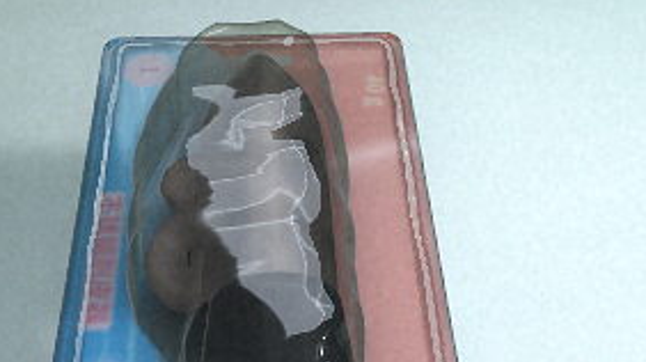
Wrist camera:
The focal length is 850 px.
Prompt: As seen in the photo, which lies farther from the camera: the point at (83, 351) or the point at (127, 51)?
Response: the point at (127, 51)

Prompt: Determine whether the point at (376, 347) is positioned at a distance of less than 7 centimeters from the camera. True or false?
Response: false

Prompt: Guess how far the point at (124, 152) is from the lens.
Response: about 18.8 centimeters

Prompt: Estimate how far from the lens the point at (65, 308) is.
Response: about 16.0 centimeters

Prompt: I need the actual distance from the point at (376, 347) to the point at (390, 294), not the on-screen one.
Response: about 1.2 centimeters

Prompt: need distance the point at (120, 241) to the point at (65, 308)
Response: about 1.8 centimeters

